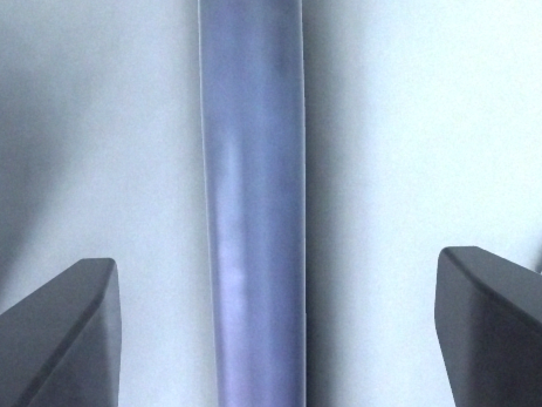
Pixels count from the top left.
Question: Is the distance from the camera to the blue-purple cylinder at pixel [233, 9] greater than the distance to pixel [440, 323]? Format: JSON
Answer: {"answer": true}

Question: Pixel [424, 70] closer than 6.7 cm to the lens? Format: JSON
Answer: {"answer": false}

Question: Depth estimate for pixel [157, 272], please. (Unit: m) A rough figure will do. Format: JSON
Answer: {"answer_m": 0.16}

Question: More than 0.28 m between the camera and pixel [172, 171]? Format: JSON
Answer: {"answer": false}

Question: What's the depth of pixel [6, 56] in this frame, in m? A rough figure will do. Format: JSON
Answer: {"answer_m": 0.15}

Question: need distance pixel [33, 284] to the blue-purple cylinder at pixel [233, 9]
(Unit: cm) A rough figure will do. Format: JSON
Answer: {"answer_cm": 6}

